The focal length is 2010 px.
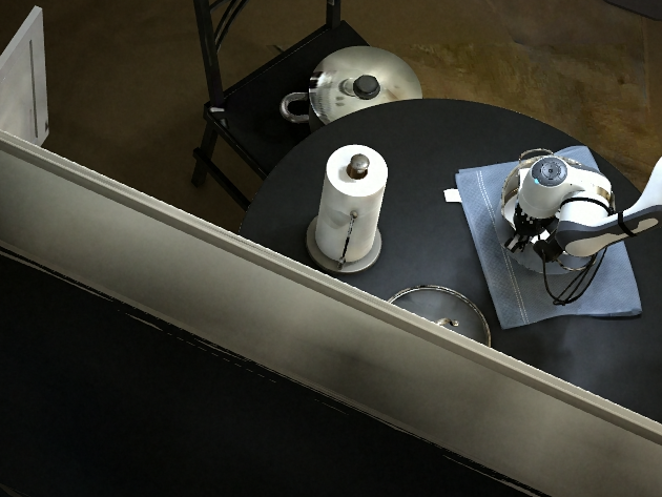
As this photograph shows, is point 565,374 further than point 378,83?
No

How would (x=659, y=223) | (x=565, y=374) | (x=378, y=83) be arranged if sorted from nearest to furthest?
(x=659, y=223), (x=565, y=374), (x=378, y=83)

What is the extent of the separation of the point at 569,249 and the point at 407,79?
3.157 ft

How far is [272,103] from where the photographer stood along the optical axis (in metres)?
4.966

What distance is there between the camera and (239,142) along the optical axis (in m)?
4.904

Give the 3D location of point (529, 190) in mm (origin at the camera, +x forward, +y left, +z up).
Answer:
(4063, -400, 117)

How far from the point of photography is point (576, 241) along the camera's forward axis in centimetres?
402.3

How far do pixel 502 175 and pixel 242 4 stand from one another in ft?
2.591

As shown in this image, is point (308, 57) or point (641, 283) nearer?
point (641, 283)

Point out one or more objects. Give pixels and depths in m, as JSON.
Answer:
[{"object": "paper towel holder", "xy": [345, 266], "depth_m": 4.401}]

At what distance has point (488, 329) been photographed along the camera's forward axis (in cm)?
436.3

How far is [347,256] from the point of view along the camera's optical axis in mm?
4383

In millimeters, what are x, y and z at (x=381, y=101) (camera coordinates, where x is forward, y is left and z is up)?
(4815, -122, 352)

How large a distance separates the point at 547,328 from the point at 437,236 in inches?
12.64

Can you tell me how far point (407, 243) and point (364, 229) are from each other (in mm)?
196

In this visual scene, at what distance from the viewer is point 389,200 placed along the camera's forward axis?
4.516 m

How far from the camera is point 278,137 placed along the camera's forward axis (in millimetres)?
4919

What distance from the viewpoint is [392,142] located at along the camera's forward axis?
15.077 feet
